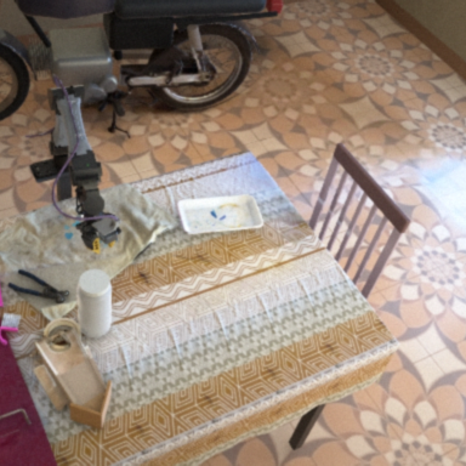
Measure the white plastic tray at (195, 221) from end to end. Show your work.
Physical size: about 27.3 cm
Opposite edges: (179, 217), (259, 210)
Size in pixels = sqrt((259 - 179)^2 + (217 - 210)^2) = 80 px
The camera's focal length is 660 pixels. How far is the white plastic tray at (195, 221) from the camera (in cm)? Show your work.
Distance from the camera = focal length * physical size / size in pixels = 660 * 27.3 / 80 = 225.2 cm
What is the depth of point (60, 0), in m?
2.886
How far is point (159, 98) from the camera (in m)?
3.669
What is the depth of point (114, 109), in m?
3.363
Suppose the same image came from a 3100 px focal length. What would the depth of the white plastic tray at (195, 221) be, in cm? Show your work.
Distance from the camera = focal length * physical size / size in pixels = 3100 * 27.3 / 80 = 1057.9 cm
